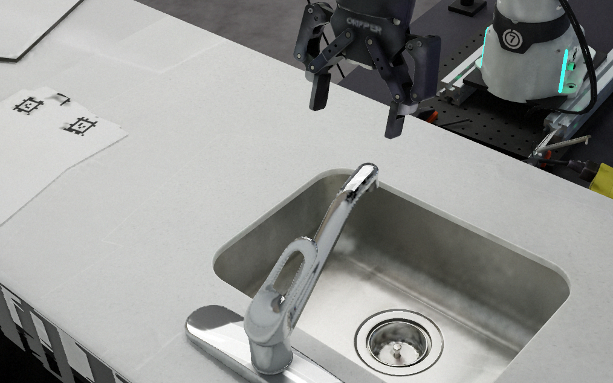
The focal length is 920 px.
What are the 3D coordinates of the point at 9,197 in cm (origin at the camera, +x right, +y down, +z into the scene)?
(-40.4, 0.9, 125.7)

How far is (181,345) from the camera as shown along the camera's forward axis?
103.1 centimetres

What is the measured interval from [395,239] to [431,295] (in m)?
0.092

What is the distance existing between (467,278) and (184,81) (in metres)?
0.554

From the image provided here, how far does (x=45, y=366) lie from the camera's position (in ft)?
3.376

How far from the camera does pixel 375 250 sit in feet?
4.355

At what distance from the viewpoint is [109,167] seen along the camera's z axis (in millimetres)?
1301

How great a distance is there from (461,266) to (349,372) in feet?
0.990

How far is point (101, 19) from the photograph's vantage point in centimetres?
164.8

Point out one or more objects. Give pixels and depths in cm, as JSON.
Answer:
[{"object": "chrome faucet fixture", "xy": [225, 328], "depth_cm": 102.7}, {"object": "white paper sheet", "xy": [23, 141], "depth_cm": 136.0}, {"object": "chrome tap lever handle", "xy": [266, 310], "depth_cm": 92.0}, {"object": "chrome faucet spout", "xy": [356, 188], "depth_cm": 100.3}, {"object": "metal sink strainer", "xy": [392, 346], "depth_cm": 124.6}]

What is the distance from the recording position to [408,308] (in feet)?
4.129

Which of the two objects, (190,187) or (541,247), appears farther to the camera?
(190,187)

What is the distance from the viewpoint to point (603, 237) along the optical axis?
1129 mm

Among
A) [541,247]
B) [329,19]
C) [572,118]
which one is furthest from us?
[572,118]

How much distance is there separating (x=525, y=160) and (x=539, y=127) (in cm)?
14.4

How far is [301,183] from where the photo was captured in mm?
1246

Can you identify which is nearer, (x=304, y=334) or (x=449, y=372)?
(x=304, y=334)

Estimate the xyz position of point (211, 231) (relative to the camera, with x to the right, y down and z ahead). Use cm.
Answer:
(-12.2, 5.1, 118.1)
